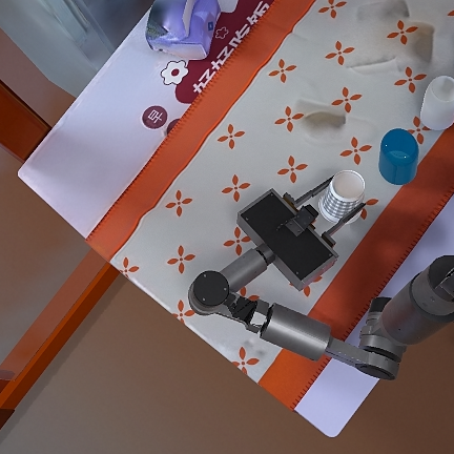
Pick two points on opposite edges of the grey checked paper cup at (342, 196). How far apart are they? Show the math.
True size ≈ 5.7 cm
Edges: (328, 187), (356, 205)
Apparent size = √((356 - 328)² + (205 - 187)²) = 33 px
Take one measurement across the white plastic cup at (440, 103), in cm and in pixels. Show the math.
True size ≈ 10.6 cm
Edges: (434, 130), (447, 76)
Apparent size = √((447 - 434)² + (130 - 76)²) = 56 px
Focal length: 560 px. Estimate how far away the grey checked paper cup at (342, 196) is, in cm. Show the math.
Depth = focal length × true size / apparent size = 560 × 5.7 / 33 = 96.7 cm
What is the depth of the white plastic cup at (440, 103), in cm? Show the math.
Depth = focal length × true size / apparent size = 560 × 10.6 / 56 = 106.0 cm
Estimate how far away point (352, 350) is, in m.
0.834
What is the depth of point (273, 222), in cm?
93.5
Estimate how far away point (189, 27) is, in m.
1.227
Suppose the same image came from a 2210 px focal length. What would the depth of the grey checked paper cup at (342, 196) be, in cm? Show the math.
Depth = focal length × true size / apparent size = 2210 × 5.7 / 33 = 381.7 cm
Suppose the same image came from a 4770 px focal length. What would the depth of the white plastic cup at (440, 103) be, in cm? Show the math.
Depth = focal length × true size / apparent size = 4770 × 10.6 / 56 = 902.9 cm
